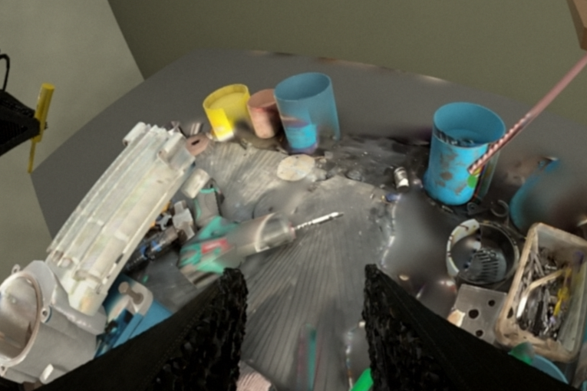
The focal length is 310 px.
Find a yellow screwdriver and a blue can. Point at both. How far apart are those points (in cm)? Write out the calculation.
Yellow screwdriver: pixel (42, 110), depth: about 23.7 cm
Blue can: pixel (308, 102), depth: about 49.8 cm
Offset in the image plane: about 29.1 cm
Depth offset = 49.8 - 23.7 = 26.1 cm
Straight-line distance = sqrt(offset in the image plane^2 + depth offset^2) = sqrt(29.1^2 + 26.1^2) = 39.1 cm
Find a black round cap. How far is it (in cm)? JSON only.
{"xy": [486, 241], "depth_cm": 37.2}
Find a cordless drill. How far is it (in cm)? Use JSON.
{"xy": [202, 261], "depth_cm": 40.6}
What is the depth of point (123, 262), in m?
0.233
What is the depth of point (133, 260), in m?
0.455
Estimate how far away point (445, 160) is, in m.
0.392
